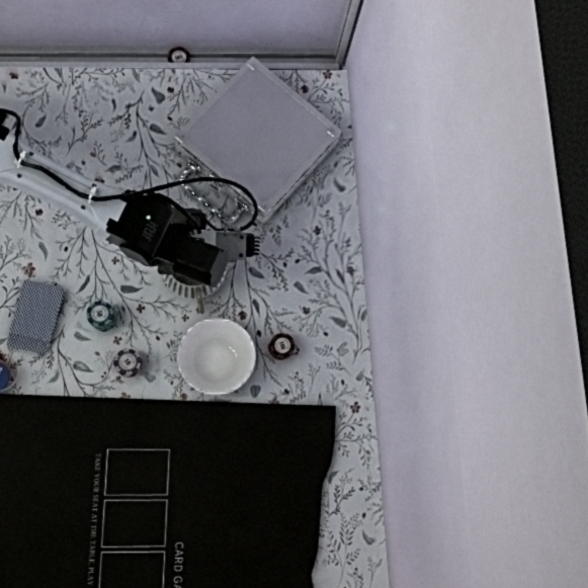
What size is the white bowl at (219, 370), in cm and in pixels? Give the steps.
Actual size: about 12.2 cm
Edge pixels: (177, 356), (255, 356)
Size in pixels = 255 - 177 = 78 px
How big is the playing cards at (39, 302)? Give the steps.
Actual size: about 9.0 cm
Edge pixels: (29, 337), (45, 283)
Size in pixels = sqrt((45 - 29)^2 + (337 - 283)^2) = 56 px
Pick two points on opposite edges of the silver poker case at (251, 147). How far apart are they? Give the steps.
Actual size: about 20.5 cm
Edge pixels: (204, 104), (296, 188)
Size in pixels = sqrt((296 - 204)^2 + (188 - 104)^2) = 125 px
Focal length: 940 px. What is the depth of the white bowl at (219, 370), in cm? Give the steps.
Distance from the camera = focal length * actual size / size in pixels = 940 * 12.2 / 78 = 147.0 cm
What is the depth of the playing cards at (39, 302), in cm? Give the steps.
Distance from the camera = focal length * actual size / size in pixels = 940 * 9.0 / 56 = 151.1 cm
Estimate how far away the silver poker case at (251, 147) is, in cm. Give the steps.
Distance from the camera = focal length * actual size / size in pixels = 940 * 20.5 / 125 = 154.2 cm
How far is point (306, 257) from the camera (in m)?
1.595
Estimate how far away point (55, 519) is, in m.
1.438
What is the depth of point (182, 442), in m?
1.492
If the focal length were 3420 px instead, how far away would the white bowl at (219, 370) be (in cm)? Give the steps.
Distance from the camera = focal length * actual size / size in pixels = 3420 * 12.2 / 78 = 534.9 cm
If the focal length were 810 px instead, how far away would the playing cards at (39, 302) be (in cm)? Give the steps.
Distance from the camera = focal length * actual size / size in pixels = 810 * 9.0 / 56 = 130.2 cm
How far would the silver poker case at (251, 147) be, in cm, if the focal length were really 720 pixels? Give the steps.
Distance from the camera = focal length * actual size / size in pixels = 720 * 20.5 / 125 = 118.1 cm
